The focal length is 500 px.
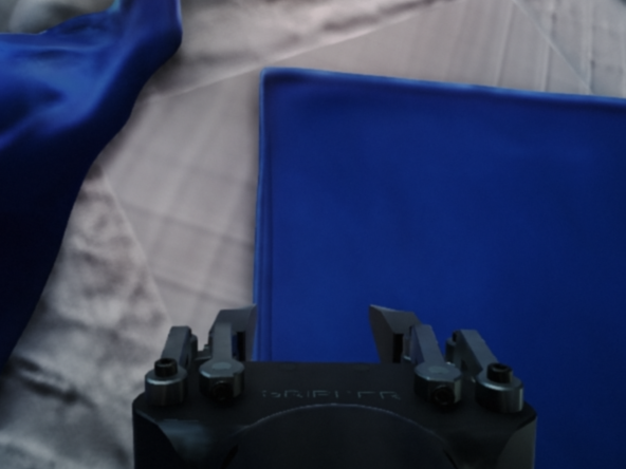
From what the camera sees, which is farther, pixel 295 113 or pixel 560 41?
pixel 560 41

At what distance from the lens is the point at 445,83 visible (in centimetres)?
35.6

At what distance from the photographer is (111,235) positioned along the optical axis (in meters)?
0.276

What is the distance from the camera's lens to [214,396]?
0.372 feet

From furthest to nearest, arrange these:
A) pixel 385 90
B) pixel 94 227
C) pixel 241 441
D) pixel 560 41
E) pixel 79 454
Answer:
pixel 560 41 → pixel 385 90 → pixel 94 227 → pixel 79 454 → pixel 241 441

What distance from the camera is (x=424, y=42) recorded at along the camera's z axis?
385mm

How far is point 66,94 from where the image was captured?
10.53 inches

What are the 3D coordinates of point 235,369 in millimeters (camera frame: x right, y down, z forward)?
(-19, 32, 120)

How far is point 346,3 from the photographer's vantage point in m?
0.384

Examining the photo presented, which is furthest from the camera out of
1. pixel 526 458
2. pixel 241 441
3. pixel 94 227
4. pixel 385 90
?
pixel 385 90

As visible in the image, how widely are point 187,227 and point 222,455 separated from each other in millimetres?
207

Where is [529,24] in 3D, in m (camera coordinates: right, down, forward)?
(0.175, -0.172, 0.417)

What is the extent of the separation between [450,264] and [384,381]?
0.185 m

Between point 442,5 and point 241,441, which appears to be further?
point 442,5

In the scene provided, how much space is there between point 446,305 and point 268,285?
0.103m

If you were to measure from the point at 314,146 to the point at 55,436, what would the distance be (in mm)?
214

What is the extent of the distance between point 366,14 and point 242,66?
0.371ft

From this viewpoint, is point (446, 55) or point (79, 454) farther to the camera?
point (446, 55)

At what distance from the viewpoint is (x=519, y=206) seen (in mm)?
330

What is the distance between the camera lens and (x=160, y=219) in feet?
0.939

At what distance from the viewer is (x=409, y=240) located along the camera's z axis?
0.303m

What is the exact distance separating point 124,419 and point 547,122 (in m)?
0.333

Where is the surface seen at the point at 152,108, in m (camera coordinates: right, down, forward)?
(-0.105, -0.082, 0.313)
